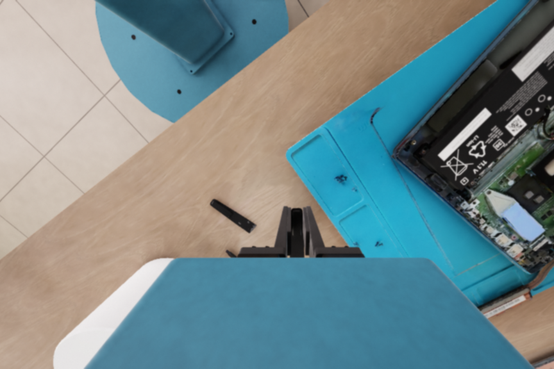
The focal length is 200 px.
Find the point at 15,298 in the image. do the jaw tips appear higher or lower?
Higher.

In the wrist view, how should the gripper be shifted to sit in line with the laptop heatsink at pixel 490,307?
Right 256mm; down 148mm.

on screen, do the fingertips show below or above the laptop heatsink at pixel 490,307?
Above.

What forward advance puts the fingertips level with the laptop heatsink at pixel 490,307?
Roughly 23mm.

